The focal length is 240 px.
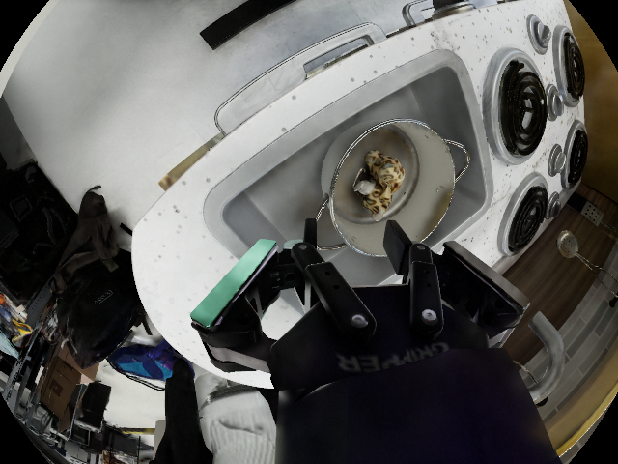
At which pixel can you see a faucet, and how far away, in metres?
(539, 321), 0.147 metres

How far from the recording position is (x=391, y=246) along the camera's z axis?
151 mm

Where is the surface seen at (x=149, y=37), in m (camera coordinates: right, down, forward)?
(-0.465, -0.566, 0.420)

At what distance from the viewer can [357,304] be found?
0.255 feet

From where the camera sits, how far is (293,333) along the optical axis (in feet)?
0.25

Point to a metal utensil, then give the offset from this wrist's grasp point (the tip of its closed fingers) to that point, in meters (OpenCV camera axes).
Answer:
(574, 249), offset (0.368, 0.029, 0.030)

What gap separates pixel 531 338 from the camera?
0.705 feet

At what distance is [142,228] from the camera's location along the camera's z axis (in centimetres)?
15.7

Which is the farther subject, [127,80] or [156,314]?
[127,80]

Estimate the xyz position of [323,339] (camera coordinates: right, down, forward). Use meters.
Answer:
(0.005, 0.035, 0.072)

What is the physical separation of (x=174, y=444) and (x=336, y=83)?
86.0 cm

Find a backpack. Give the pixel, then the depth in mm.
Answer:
[87, 253], 509 mm

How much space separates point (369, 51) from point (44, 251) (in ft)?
3.26

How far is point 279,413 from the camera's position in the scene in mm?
51

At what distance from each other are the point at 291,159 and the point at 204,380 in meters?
0.78

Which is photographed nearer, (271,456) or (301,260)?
(301,260)

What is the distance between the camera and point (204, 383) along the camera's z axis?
2.076 feet

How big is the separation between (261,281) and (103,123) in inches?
32.66

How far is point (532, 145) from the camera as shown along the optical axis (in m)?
0.18

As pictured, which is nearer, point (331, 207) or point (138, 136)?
point (331, 207)
